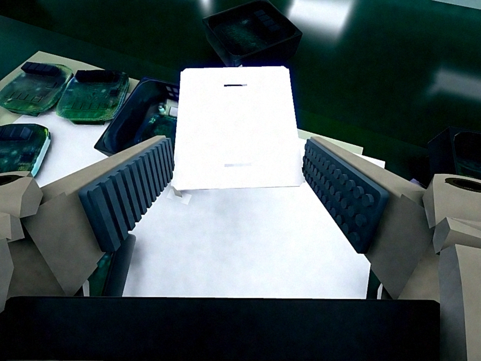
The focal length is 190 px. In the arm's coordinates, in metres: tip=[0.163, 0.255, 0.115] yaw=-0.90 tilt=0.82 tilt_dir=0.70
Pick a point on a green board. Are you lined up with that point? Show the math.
Green board: at (32, 98)
Going straight down, the gripper lands at: (241, 202)
Offset right in the image ≈ -0.269 m
Offset up in the image ≈ 0.131 m
Image right, in the arm's axes = (cos(yaw), sin(yaw)) = (cos(-0.90), sin(-0.90)) = (0.622, -0.783)
Image up, in the arm's axes = (-sin(yaw), cos(yaw)) = (0.783, 0.622)
Move = offset right · image right + offset up · image up = -0.269 · (0.622, -0.783) + 0.131 · (0.783, 0.622) = (-0.065, 0.292) m
New position = tip + move = (0.163, 0.255) + (-0.065, 0.292) = (0.098, 0.547) m
Length of the move = √((-0.065)² + 0.292²) = 0.299 m
Lined up (within 0.02 m)? 0.299 ≥ 0.02, so no
